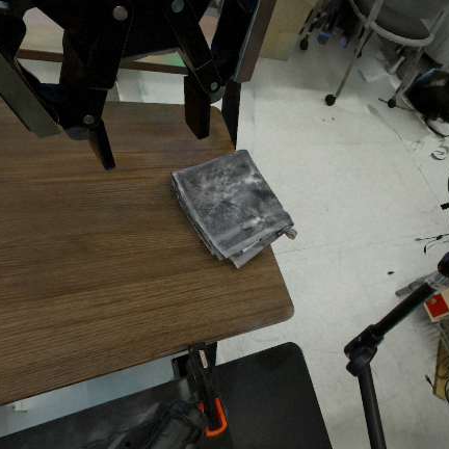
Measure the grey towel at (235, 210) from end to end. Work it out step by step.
Physical size ≈ 17.7 cm
Edge pixels: (205, 162), (260, 251)
Size in pixels = √((260 − 205)² + (251 − 162)²) = 105 px
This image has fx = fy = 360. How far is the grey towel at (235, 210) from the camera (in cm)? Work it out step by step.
Distance from the camera = focal length × physical size ÷ size in pixels = 360 × 17.7 ÷ 105 = 60.7 cm
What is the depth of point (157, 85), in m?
1.675
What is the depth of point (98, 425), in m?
0.408
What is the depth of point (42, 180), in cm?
52.4
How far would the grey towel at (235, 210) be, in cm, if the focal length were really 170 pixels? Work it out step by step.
Distance from the camera = focal length × physical size ÷ size in pixels = 170 × 17.7 ÷ 105 = 28.7 cm
